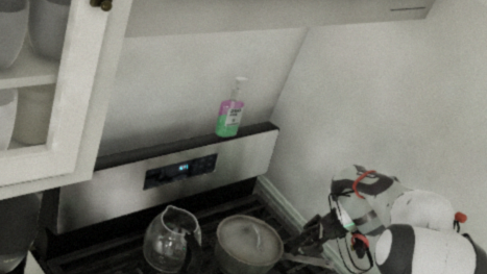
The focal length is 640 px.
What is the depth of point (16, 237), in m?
1.282
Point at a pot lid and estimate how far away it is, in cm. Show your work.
Pixel: (246, 232)
Edges: (219, 225), (281, 256)
Size in pixels = sqrt((281 - 219)^2 + (256 - 225)^2) = 69 px
Real size ≈ 19.5 cm
Depth = focal length * real size / size in pixels = 640 * 19.5 / 69 = 180.9 cm
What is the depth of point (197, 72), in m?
1.735
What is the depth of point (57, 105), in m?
1.050
